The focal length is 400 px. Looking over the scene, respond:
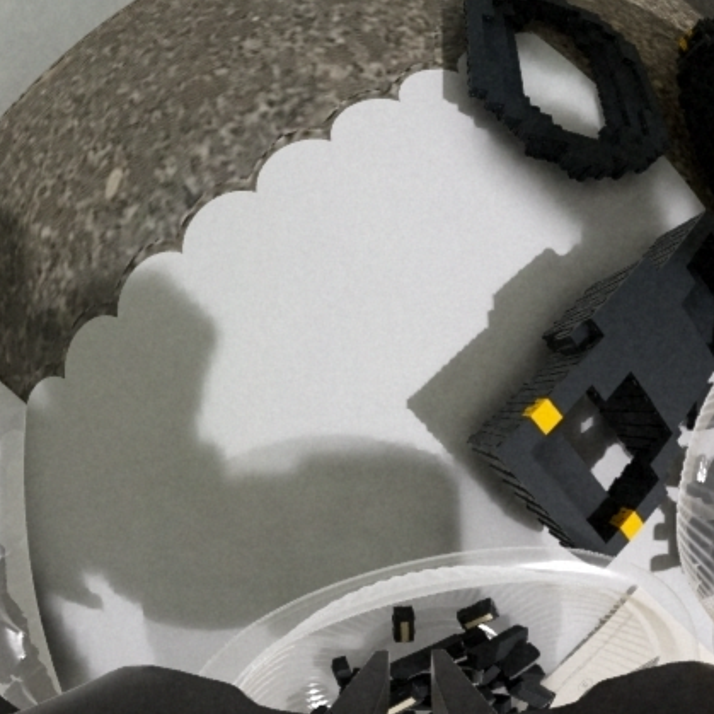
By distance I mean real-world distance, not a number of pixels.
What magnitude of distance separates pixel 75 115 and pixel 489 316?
243 millimetres

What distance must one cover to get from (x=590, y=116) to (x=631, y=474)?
17.0 centimetres

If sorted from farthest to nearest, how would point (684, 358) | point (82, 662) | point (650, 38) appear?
1. point (650, 38)
2. point (82, 662)
3. point (684, 358)

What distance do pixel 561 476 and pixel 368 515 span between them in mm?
67

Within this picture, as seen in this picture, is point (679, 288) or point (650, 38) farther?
point (650, 38)

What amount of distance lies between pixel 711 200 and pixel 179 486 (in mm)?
294

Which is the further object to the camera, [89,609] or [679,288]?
[89,609]

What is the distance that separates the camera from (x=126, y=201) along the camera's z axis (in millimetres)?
149

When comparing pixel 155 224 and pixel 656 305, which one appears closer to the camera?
pixel 656 305

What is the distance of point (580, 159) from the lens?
130mm

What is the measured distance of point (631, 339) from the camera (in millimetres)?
101

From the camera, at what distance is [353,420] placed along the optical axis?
0.136 m

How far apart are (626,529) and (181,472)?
0.153 metres

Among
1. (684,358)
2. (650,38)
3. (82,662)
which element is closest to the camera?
(684,358)

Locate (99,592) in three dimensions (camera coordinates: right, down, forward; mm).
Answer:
(-117, 98, 129)

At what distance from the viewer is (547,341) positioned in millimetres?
136

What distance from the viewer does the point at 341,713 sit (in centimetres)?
6.6

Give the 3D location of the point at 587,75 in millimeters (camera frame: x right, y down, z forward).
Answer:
(119, -159, 156)

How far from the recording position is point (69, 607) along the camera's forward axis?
12.8 cm

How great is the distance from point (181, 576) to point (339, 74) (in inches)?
8.85

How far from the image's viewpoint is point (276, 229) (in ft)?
0.476

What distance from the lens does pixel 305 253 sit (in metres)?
0.144

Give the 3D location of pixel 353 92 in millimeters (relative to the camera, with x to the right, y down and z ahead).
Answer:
(-5, -119, 153)
